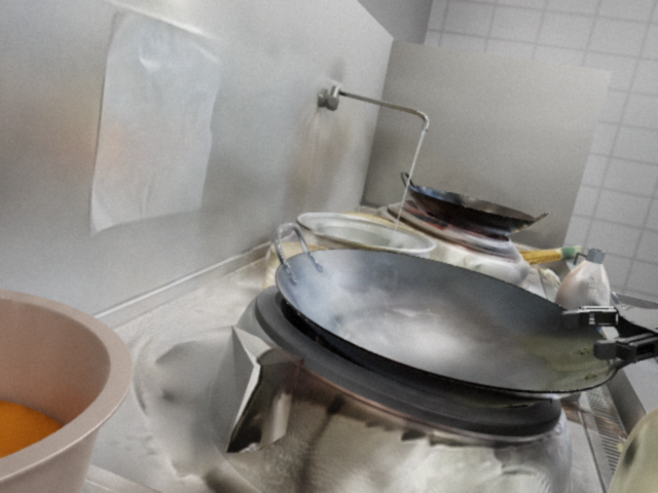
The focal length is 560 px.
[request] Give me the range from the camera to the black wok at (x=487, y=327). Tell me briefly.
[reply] Somewhere near 0.894 m.
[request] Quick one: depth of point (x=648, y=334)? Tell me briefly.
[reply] Somewhere near 0.557 m.
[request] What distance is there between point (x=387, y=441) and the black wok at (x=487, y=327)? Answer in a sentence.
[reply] It's about 0.376 m.
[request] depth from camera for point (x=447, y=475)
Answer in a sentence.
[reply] It's 0.581 m away.
